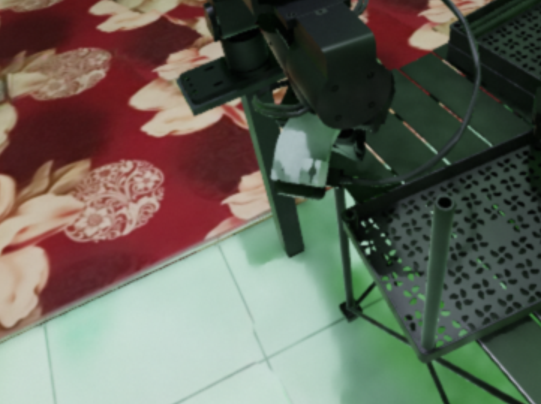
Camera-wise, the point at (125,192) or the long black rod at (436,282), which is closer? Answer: The nearer one is the long black rod at (436,282).
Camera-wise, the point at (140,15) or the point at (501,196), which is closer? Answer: The nearer one is the point at (501,196).
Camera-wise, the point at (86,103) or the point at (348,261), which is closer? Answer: The nearer one is the point at (348,261).
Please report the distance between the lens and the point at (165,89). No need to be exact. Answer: It's about 154 centimetres away.
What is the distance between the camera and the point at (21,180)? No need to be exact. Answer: Around 140 centimetres.
